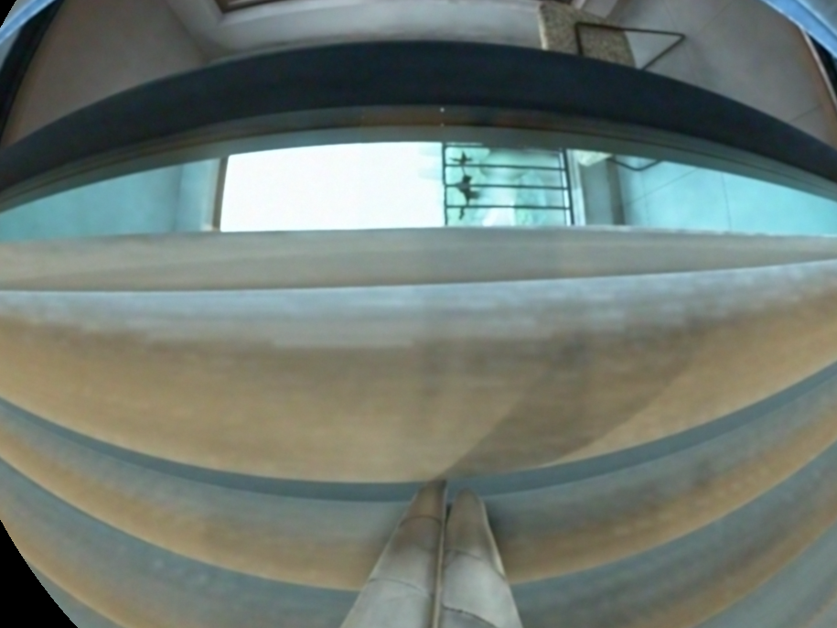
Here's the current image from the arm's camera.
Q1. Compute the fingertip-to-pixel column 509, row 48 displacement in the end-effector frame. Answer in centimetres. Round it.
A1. right by 6 cm / up by 29 cm / forward by 25 cm

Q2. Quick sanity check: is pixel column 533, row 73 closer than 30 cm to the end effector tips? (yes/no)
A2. no

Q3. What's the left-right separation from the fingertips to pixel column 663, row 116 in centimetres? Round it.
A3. right by 24 cm

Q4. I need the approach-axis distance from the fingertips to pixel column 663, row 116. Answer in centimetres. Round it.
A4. 26 cm

